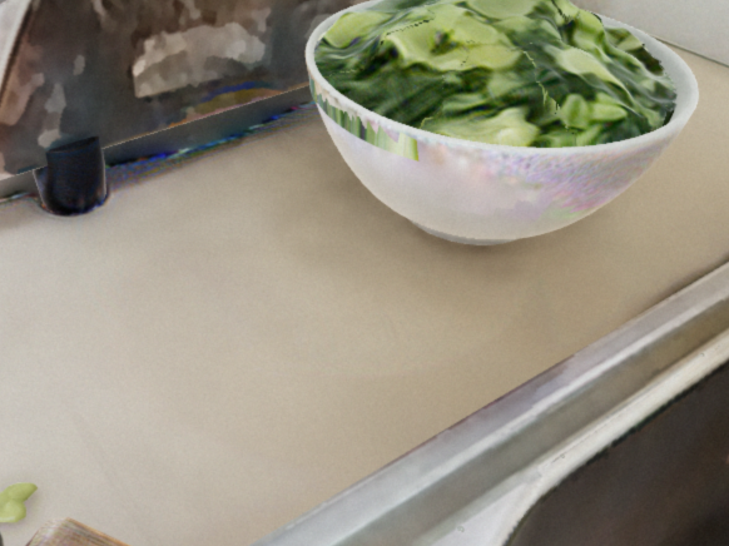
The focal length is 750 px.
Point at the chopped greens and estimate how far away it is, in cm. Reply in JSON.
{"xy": [481, 23], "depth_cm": 29.2}
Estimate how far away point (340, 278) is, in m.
0.310
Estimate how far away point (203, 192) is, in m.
0.361
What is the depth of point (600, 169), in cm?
26.0
